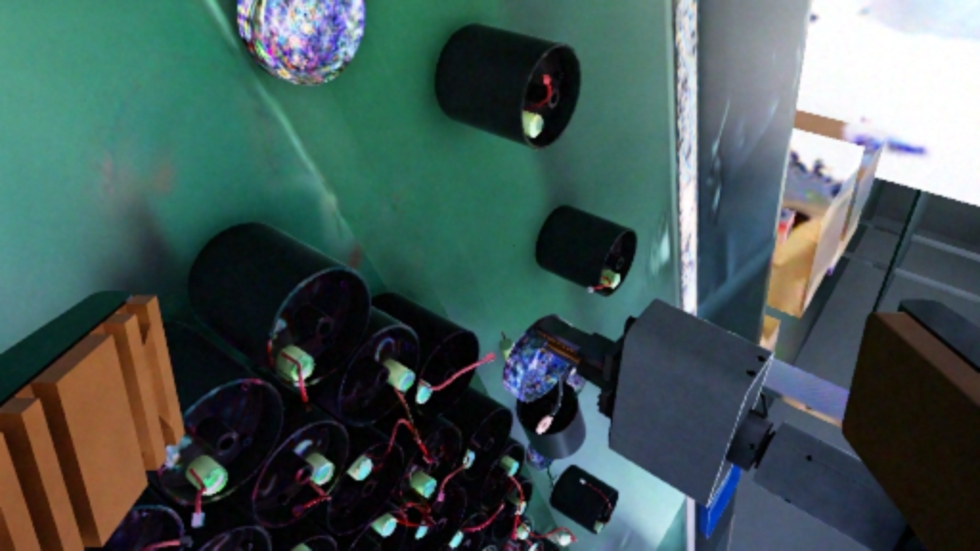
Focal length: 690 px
Q1. Give me the side offset to the black case at (378, 381), measured from the fingertips. (in centimetres)
A1. The horizontal offset in the image from the tool tip to the black case at (378, 381) is 8.5 cm left.

Q2. Give me the side offset to point (385, 356), measured from the fingertips. (in centimetres)
A2. The horizontal offset in the image from the tool tip to point (385, 356) is 8.5 cm left.

Q3. Give me the side offset to point (291, 421), measured from the fingertips. (in centimetres)
A3. The horizontal offset in the image from the tool tip to point (291, 421) is 13.0 cm left.

Q4. Give me the side offset to point (349, 194), measured from the fingertips. (in centimetres)
A4. The horizontal offset in the image from the tool tip to point (349, 194) is 11.2 cm left.

Q5. how much further forward from the jaw tips to the black case at (378, 381)
(in centimetres)
A5. The approach-axis offset between the TCP and the black case at (378, 381) is 33.2 cm.

Q6. My camera shows the black case at (378, 381); should I move up or down in this frame to point straight at it?
A6. To be aimed dead at the black case at (378, 381), I should move in my camera view down.

Q7. How far do you have to raise or lower the gripper, in its own frame, to point straight at point (291, 421), in centimetres?
A7. Relative to where the jaws point in the wrist view, point (291, 421) is 20.8 cm down.

Q8. If the end effector travels 60 cm straight along where it's pointed, does it stop short of point (385, 356)?
A8. No

